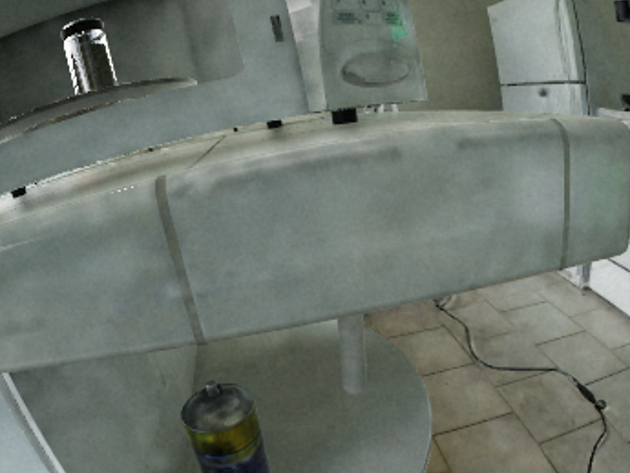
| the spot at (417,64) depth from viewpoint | 31.9 cm |
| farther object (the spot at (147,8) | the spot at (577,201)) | the spot at (147,8) |
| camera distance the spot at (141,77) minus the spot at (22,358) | 42.9 cm |
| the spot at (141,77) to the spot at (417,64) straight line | 43.0 cm |
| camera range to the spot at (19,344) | 12.8 cm |
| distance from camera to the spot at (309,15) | 28.3 cm |
